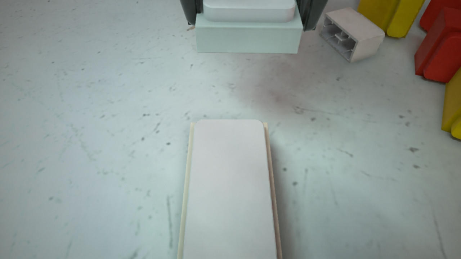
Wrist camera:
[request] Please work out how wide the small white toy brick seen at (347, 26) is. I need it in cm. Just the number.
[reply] 2.6
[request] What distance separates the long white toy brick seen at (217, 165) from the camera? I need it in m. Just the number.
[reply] 0.105
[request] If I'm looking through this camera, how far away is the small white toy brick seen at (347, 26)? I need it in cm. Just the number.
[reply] 17.6
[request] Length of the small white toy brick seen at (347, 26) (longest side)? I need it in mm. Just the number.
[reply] 39
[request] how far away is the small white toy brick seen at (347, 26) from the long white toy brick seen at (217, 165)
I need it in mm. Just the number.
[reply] 125
